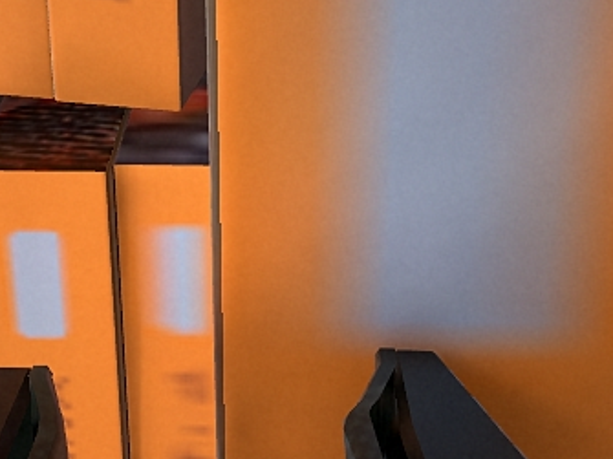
Seen from the camera, the spot at pixel <182, 445> lies at a depth of 12.5 inches.
The spot at pixel <290, 202> is at a depth of 3.0 inches.
The camera is separated from the spot at pixel <123, 46> by 11.4 inches.
Relative to the camera, the spot at pixel <21, 291> sits at a depth of 11.6 inches.
The spot at pixel <551, 247> lies at a distance from the spot at pixel <354, 432> of about 0.7 inches.
From the spot at pixel <290, 202> to the spot at pixel <21, 291> it is 8.9 inches.
The spot at pixel <354, 432> has a depth from the camera of 2.6 inches.
The camera sees the spot at pixel <551, 247> at a depth of 3.0 inches.
